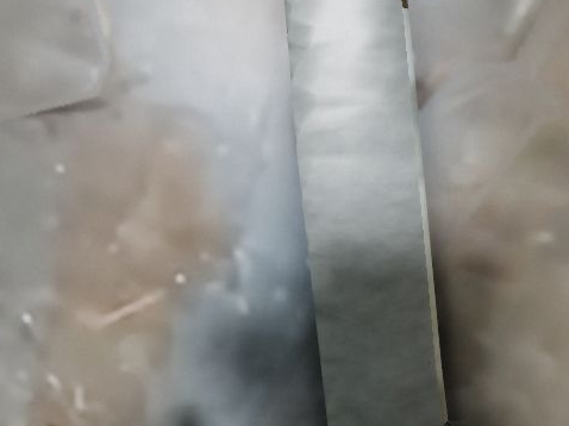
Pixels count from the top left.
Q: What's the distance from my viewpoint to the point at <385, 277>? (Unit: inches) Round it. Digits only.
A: 4
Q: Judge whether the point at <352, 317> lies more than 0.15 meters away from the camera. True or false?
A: False.
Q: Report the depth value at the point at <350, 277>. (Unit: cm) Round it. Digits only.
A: 11
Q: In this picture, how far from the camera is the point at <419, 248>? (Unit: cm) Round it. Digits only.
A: 11
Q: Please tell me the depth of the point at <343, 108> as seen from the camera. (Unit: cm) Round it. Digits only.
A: 11
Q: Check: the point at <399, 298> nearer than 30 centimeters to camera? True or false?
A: True.
